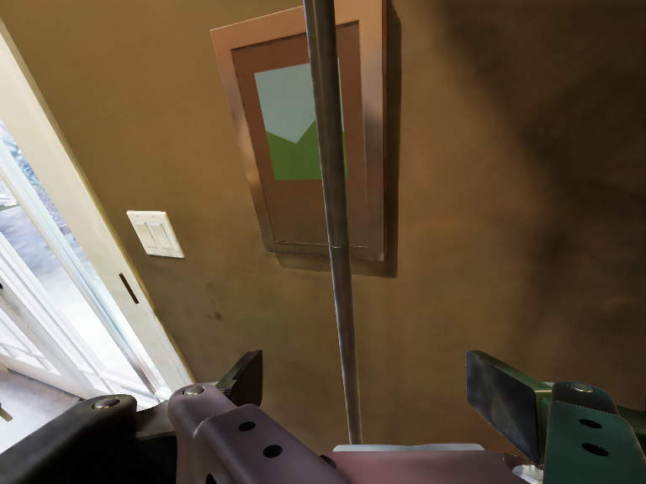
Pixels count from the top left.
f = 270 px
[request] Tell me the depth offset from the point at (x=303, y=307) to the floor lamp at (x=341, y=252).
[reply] -35.1cm.
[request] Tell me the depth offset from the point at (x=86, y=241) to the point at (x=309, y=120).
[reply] -36.6cm.
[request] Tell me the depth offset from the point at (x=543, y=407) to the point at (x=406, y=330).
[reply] 43.6cm.
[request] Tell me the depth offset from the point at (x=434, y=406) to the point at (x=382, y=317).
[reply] -7.8cm.
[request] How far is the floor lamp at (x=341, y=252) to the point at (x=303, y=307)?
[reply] 37.9cm.
